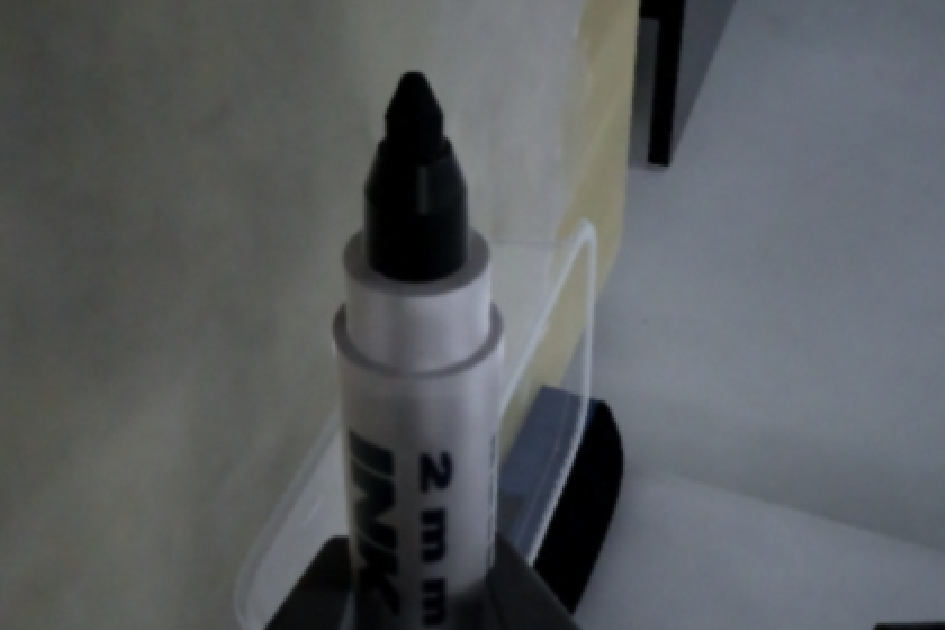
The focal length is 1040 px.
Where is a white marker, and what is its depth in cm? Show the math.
Pixel: (412, 608)
Endpoints: (342, 457), (498, 457)
Size in the image = 498 - 342 = 156 px
Actual size ≈ 1.4 cm
Distance = focal length · actual size / size in the image = 1040 · 1.4 / 156 = 9.3 cm
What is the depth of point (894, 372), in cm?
64.4
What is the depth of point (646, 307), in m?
0.700
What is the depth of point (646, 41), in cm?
94.3
